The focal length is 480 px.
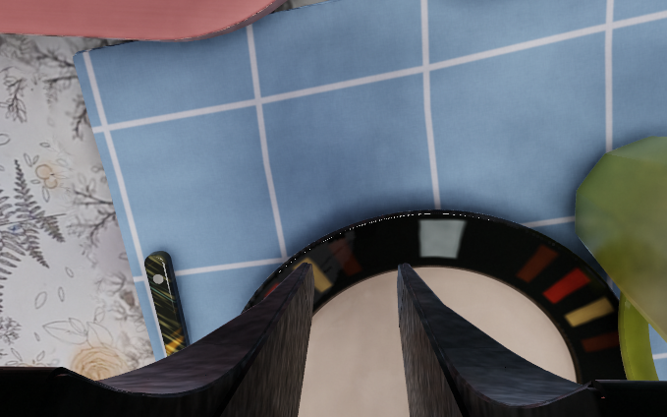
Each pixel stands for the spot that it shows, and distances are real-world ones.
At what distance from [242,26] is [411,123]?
0.09 m

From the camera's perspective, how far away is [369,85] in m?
0.23

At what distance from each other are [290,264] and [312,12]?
4.67 inches

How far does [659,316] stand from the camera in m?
0.15

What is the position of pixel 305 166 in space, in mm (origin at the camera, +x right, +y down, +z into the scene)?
(-14, -21, 240)

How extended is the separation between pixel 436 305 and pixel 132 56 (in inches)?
7.83

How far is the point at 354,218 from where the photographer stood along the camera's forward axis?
24.5cm

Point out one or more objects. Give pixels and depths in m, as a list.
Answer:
- dark handled utensil (161,266): 0.250 m

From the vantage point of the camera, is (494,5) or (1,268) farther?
(1,268)

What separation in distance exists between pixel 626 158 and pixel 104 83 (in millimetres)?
242

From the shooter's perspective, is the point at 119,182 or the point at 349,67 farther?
the point at 119,182

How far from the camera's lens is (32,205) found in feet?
0.86

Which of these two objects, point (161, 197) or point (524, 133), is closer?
point (524, 133)

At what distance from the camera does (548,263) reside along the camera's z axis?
0.741 feet

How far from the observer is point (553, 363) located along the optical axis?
25.2 cm

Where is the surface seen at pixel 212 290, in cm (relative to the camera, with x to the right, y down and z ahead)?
(-6.6, 4.5, 26.2)

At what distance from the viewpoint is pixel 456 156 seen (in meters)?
0.23

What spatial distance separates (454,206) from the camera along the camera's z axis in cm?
23.9
